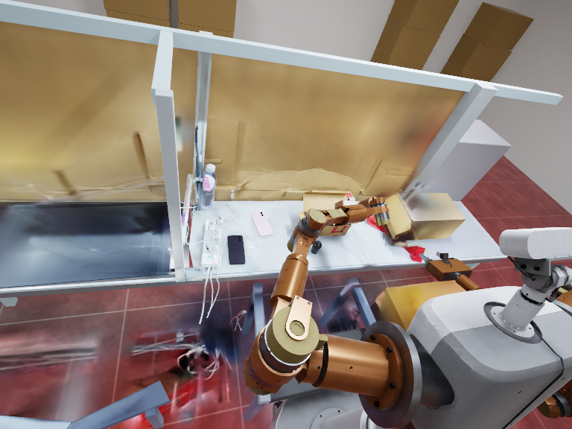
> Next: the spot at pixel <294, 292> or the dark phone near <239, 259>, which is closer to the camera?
I'd say the spot at pixel <294, 292>.
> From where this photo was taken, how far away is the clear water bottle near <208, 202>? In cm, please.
Close to 126 cm.
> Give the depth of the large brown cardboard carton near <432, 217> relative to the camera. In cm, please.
Estimated at 138 cm.
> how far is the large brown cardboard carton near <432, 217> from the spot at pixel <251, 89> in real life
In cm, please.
Looks like 102 cm.
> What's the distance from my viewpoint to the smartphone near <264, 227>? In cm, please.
The depth is 129 cm.
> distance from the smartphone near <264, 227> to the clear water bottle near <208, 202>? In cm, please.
Around 27 cm, point to point.
